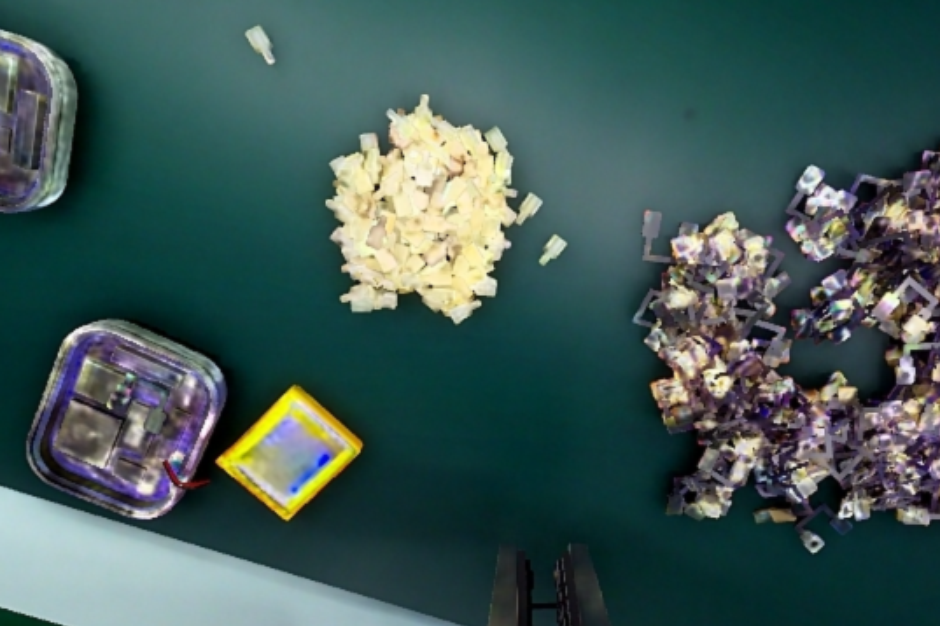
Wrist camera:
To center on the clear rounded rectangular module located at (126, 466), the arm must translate left.
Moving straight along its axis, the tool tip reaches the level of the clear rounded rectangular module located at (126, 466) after 2 centimetres.
